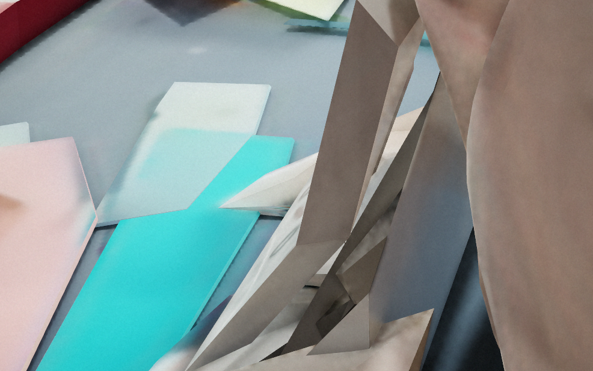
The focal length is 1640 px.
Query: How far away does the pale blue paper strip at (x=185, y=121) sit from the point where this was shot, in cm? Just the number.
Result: 44.0
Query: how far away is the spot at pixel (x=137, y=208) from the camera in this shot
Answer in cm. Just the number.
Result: 40.4
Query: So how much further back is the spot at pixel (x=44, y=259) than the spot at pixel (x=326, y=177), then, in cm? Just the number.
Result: 10.3
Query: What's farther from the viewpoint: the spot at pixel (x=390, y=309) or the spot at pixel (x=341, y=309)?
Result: spot at pixel (x=341, y=309)
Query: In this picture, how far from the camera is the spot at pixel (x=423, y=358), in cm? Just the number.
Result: 35.0
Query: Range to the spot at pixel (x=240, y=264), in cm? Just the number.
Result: 38.5
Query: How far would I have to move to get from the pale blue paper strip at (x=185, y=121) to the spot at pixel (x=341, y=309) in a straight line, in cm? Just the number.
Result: 10.1
